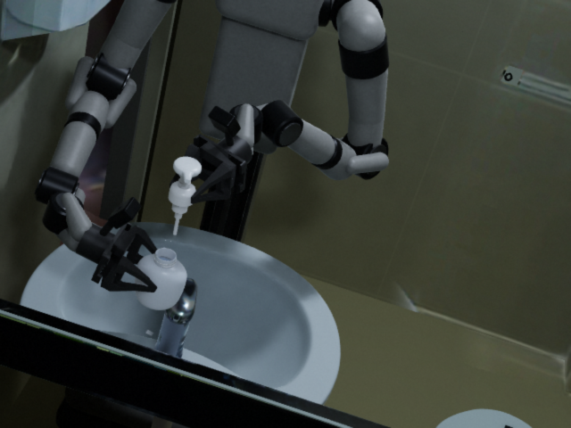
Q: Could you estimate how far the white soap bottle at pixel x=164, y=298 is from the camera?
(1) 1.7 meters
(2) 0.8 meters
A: (1) 1.7 meters
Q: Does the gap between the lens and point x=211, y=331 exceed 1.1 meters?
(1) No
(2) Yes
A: (2) Yes
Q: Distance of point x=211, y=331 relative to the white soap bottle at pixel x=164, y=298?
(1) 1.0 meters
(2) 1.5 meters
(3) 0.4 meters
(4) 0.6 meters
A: (3) 0.4 meters
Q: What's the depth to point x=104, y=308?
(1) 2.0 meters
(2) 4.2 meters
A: (1) 2.0 meters
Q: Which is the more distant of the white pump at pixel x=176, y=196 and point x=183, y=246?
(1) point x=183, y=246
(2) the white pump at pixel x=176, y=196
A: (1) point x=183, y=246
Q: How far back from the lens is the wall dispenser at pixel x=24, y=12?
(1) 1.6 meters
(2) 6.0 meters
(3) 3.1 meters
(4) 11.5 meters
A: (1) 1.6 meters
